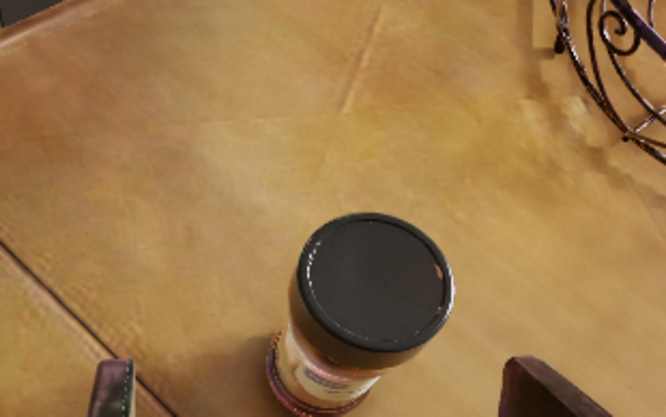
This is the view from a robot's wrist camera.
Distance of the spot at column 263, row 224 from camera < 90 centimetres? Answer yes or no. yes
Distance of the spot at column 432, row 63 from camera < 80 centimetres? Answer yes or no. yes
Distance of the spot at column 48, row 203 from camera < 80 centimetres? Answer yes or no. yes
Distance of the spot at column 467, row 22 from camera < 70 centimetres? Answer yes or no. yes
